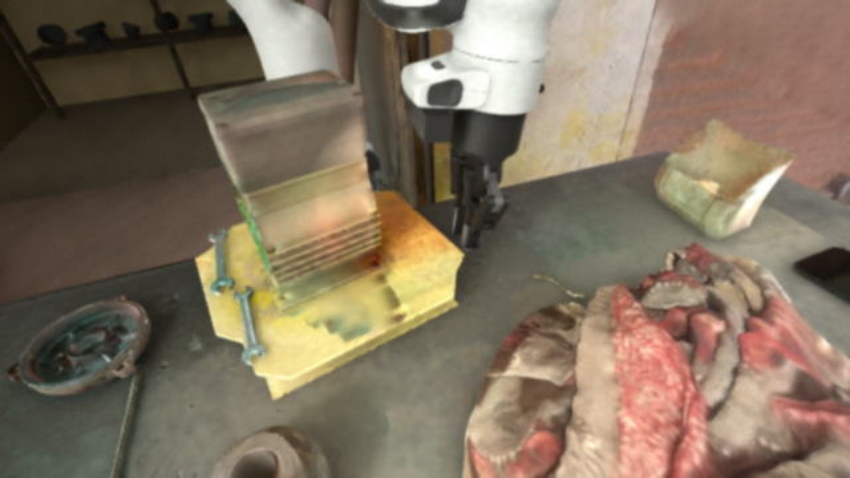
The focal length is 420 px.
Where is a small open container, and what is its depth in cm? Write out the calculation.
Location: (753, 174)
Edge pixels: (677, 146), (762, 202)
Apparent size = sqrt((762 - 677)^2 + (202 - 146)^2) = 102 px
True size ≈ 12.5 cm
Distance from the camera = focal length * true size / apparent size = 420 * 12.5 / 102 = 51.5 cm
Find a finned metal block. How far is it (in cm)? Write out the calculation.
Location: (308, 225)
Edge pixels: (273, 79), (347, 283)
Apparent size = sqrt((347 - 273)^2 + (283 - 79)^2) = 217 px
True size ≈ 20.5 cm
Distance from the camera = focal length * true size / apparent size = 420 * 20.5 / 217 = 39.7 cm
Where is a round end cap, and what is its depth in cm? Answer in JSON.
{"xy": [106, 340], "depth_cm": 43.1}
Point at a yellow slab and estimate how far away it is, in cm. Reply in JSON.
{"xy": [423, 282], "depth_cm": 43.4}
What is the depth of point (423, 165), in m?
1.277
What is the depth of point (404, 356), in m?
0.423
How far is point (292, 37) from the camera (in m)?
0.569
